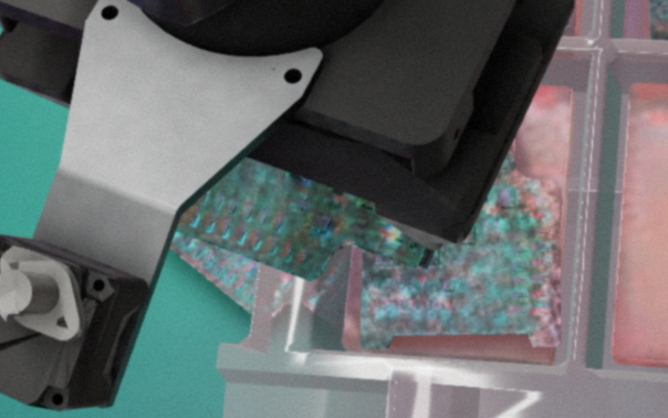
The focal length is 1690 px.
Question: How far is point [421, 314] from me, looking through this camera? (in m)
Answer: Estimated at 0.457 m.

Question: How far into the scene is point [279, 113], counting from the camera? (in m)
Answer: Estimated at 0.322 m.

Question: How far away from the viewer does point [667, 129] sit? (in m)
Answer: 0.463 m, roughly.

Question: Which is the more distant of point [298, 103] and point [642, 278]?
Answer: Point [642, 278] is more distant.

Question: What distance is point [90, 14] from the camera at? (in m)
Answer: 0.337 m or so.

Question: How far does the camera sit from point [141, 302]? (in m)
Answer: Roughly 0.314 m from the viewpoint.

